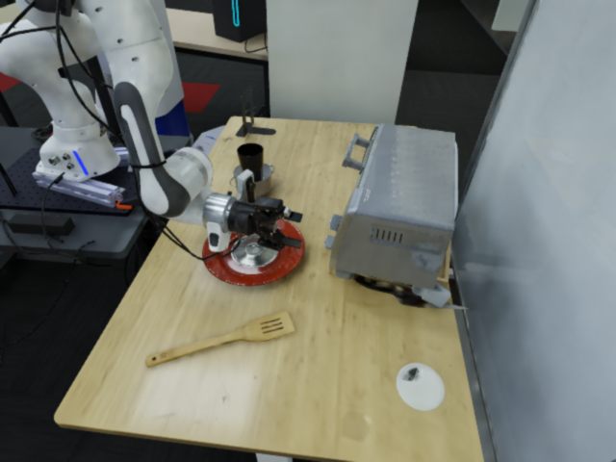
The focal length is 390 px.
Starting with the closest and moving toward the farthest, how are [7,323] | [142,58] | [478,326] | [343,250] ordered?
1. [142,58]
2. [343,250]
3. [478,326]
4. [7,323]

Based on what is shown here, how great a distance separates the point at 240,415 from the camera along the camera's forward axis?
688 mm

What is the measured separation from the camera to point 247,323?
820mm

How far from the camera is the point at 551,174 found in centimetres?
89.6

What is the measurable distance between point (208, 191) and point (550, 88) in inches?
33.76

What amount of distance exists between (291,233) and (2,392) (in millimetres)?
1296

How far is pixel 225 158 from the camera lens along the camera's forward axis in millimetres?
1331

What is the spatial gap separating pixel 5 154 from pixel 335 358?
1.297m

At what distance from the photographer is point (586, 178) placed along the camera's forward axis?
30.18 inches

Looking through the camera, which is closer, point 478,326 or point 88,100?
point 88,100

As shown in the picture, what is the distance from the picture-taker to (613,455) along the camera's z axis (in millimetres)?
626

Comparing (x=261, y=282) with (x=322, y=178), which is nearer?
(x=261, y=282)

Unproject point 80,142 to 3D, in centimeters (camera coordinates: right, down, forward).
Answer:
(-61.3, -23.7, 103.8)

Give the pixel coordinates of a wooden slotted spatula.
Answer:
(254, 334)

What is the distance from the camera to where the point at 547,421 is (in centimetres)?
81.1

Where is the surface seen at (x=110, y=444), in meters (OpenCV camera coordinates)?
(-0.666, 0.718, 1.299)

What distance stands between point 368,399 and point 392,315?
0.662 feet

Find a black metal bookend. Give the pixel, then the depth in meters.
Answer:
(246, 129), 1.451 meters

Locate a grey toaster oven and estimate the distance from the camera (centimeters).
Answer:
(416, 195), 76.4 centimeters

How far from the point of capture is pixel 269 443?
2.146ft
